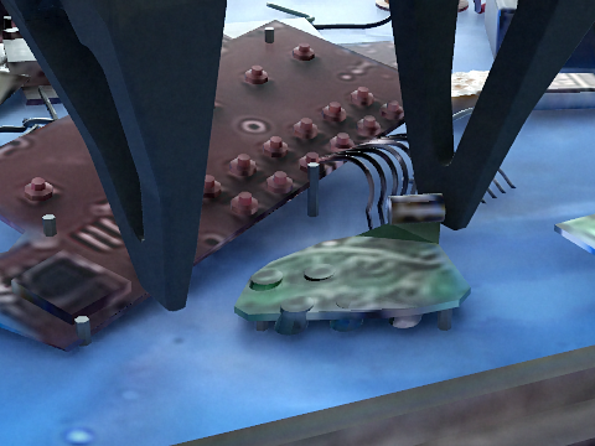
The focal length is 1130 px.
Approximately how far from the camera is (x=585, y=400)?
0.135 metres

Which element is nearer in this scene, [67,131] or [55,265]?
[55,265]

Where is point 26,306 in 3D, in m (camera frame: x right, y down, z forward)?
(-0.057, 0.018, 0.240)

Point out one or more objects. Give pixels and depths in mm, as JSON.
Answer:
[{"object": "dark wire", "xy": [36, 119], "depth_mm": 343}, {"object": "small green circuit board", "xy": [408, 281], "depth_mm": 242}]

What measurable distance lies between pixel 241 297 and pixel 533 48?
81 millimetres

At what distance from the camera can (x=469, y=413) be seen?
0.422ft

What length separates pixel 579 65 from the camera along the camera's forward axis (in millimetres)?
420

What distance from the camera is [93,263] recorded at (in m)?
0.249

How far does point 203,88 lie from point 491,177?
9.0 cm

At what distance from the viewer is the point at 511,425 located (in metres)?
0.130

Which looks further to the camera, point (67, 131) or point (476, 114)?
point (67, 131)

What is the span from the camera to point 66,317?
0.772 ft

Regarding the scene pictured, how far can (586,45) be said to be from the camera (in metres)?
0.417

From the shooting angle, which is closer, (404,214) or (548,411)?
(548,411)

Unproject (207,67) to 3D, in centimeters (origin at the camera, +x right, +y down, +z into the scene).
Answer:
(-1.5, -2.6, 18.5)

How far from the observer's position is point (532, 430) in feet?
0.424

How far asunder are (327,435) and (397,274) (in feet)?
0.412
